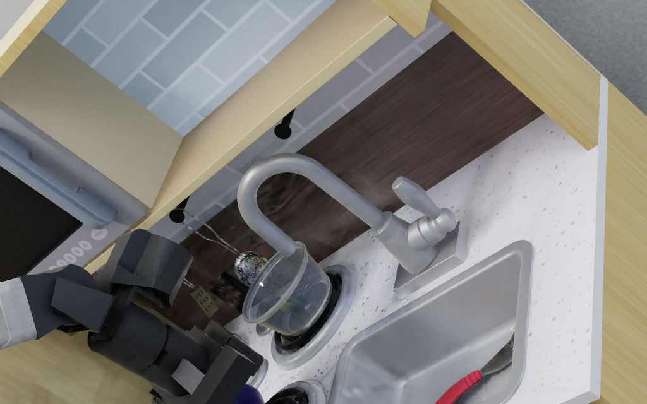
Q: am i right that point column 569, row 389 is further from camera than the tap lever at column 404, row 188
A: no
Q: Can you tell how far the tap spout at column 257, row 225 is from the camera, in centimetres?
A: approximately 107.4 cm
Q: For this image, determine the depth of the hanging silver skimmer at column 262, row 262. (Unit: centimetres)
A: approximately 127.4 cm
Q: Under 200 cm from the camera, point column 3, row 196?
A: yes
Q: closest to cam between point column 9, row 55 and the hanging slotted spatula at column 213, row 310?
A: point column 9, row 55
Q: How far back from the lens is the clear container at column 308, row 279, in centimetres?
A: approximately 118.0 cm
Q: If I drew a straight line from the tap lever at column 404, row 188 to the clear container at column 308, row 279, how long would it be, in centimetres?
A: approximately 19.8 cm
